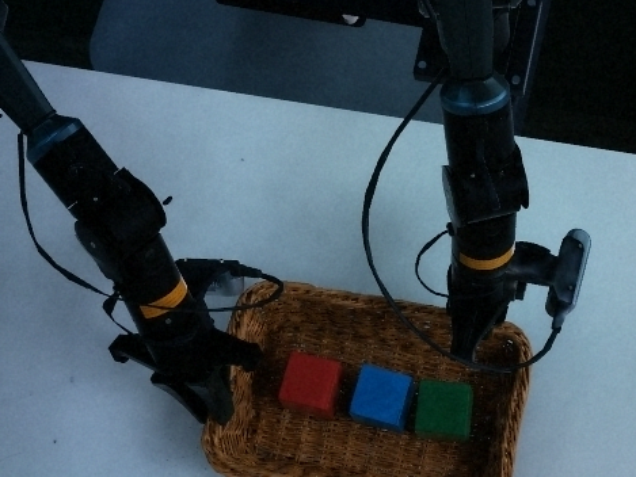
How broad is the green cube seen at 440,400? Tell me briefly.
Roughly 0.05 m.

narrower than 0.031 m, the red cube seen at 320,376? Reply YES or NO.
NO

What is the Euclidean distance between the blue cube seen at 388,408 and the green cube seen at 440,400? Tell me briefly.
It comes to 0.05 m.

